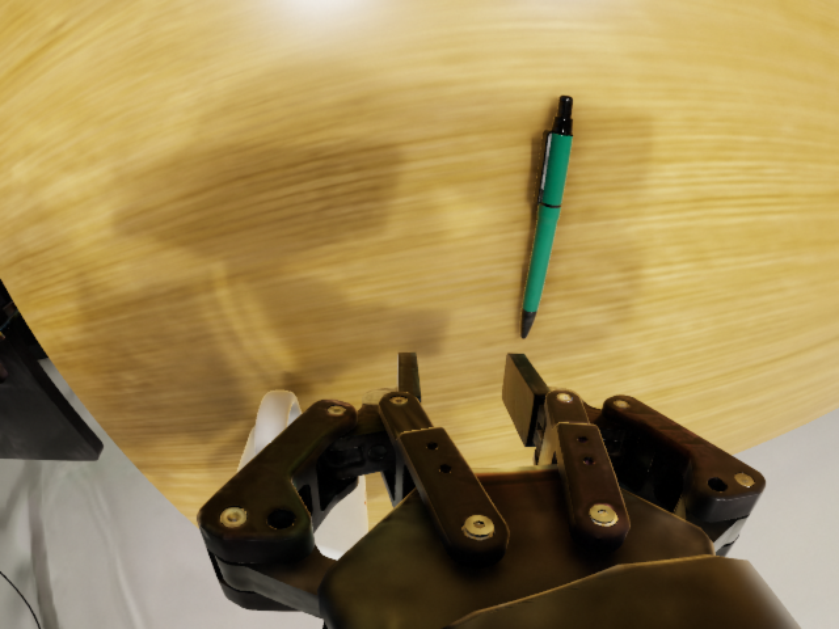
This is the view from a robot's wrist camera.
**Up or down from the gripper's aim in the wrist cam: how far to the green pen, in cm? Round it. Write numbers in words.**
Up: eight centimetres

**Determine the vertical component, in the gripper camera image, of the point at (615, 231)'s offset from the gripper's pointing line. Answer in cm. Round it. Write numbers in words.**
Up: five centimetres

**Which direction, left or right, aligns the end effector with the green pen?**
Right

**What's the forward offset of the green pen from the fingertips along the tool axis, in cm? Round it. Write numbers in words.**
Four centimetres

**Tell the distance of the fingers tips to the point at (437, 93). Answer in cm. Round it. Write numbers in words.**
Twelve centimetres

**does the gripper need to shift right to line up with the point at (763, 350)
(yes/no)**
Yes

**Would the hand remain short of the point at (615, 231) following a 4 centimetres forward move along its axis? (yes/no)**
Yes

